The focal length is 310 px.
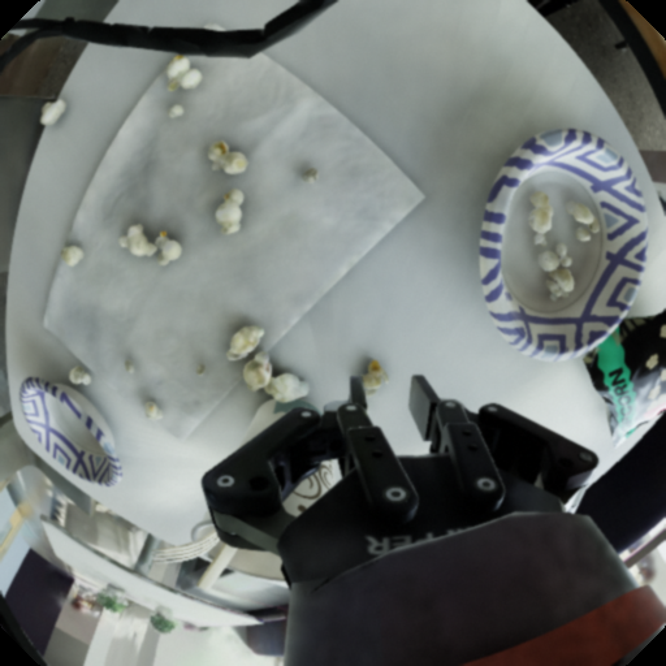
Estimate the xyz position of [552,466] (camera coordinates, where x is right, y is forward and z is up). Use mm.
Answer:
(72, 76, -44)

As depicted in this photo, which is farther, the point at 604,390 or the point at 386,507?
the point at 604,390

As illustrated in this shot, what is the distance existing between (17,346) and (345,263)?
14.50 inches

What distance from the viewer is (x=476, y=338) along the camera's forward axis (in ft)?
0.656

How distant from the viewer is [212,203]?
161 mm

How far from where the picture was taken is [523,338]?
0.159 m

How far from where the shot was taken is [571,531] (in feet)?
0.098

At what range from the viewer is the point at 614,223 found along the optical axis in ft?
0.465

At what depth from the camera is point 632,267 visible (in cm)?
13.9

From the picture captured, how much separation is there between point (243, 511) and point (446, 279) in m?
0.168

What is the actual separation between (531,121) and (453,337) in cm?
15.9

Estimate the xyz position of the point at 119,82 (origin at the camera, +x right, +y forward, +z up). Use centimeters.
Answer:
(-14.5, 12.0, 16.9)

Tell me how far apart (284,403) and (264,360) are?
38mm

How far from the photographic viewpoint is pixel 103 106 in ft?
0.413

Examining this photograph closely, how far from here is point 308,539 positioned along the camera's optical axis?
6.1cm

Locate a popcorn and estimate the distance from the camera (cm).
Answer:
[579,210], 14.3 cm

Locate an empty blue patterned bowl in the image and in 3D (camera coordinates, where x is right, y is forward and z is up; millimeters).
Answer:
(77, 420), at (-289, 250, -99)

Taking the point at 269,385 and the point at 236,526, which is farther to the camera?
the point at 269,385

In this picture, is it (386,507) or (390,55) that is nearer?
(386,507)
